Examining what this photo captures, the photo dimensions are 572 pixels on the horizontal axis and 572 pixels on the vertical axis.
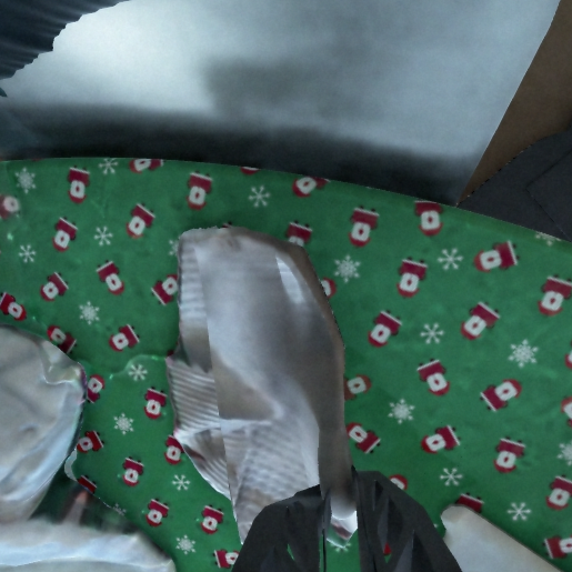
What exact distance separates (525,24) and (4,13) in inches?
7.33

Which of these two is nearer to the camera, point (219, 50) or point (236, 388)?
point (219, 50)

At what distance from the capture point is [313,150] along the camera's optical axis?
0.778 feet

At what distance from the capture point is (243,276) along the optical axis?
0.581ft

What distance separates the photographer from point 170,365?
248 mm

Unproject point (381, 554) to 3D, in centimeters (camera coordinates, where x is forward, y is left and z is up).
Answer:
(10.9, -2.7, -7.4)

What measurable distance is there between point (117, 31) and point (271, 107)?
7.4 centimetres

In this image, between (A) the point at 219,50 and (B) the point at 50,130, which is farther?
(B) the point at 50,130

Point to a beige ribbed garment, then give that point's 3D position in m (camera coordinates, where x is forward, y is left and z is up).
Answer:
(262,389), at (0.189, 0.010, -0.049)

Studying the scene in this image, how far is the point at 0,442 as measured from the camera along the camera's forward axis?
24.7 cm

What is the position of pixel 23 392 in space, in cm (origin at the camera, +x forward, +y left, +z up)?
(25.7, 16.1, -6.6)

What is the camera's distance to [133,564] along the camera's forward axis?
0.934ft

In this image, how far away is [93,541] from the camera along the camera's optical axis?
0.885 ft

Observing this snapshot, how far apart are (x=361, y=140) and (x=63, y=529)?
0.298m

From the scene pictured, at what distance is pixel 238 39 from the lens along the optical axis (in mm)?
157

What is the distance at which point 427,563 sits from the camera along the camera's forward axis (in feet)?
0.358

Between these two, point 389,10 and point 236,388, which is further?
point 236,388

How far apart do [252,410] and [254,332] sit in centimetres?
4.0
